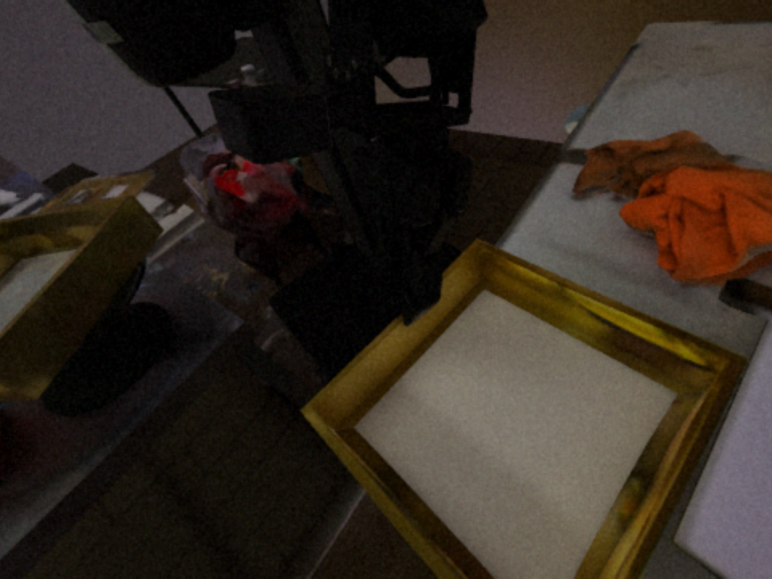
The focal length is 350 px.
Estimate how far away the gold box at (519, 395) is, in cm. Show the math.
Real size ≈ 26.3 cm
Opposite edges: (432, 572), (575, 283)
Apparent size = √((575 − 432)² + (572 − 283)²) = 322 px
Distance from the camera = focal length × real size / apparent size = 350 × 26.3 / 322 = 28.6 cm
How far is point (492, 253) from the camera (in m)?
0.392
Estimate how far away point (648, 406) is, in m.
0.316
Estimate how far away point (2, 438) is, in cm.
47.7
